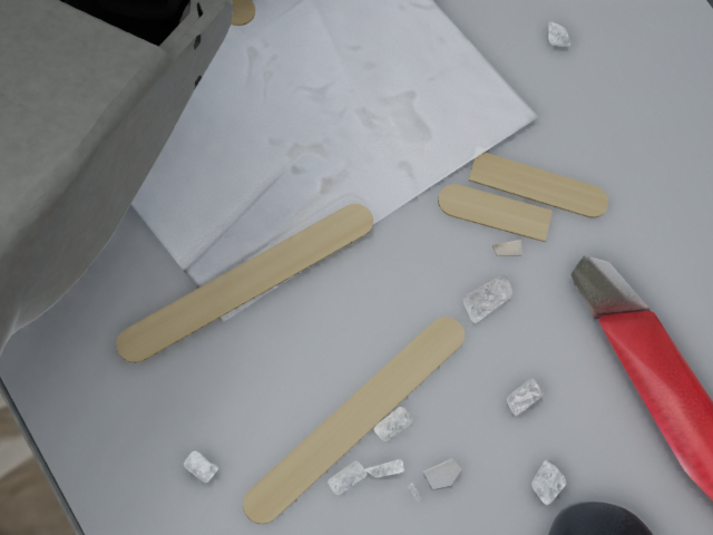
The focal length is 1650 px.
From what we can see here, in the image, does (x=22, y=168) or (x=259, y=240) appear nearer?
(x=22, y=168)

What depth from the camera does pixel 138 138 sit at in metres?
0.704

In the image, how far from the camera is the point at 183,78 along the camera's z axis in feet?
2.376

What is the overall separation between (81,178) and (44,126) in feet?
0.084

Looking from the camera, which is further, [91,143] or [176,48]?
[176,48]

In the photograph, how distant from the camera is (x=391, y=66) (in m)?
0.914

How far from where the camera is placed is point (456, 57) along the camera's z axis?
920mm

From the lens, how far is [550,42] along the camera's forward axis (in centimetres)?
93.0

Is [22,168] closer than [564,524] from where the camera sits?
Yes

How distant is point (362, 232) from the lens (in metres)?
0.872

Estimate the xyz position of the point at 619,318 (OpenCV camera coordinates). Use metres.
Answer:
(0.138, 0.027, 0.864)

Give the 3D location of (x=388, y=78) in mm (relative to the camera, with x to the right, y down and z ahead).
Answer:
(18, -104, 911)

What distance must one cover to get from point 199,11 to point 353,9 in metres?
0.198

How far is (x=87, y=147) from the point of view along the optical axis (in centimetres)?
65.7

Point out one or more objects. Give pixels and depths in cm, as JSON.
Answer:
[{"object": "grey marbled scrap", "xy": [474, 303], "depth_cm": 86.5}, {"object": "red utility knife", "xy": [648, 346], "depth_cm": 85.6}, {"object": "wooden stick", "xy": [293, 478], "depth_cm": 81.9}]

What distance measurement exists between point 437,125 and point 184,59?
0.224 meters

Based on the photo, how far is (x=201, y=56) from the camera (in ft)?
2.407

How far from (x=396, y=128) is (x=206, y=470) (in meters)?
0.219
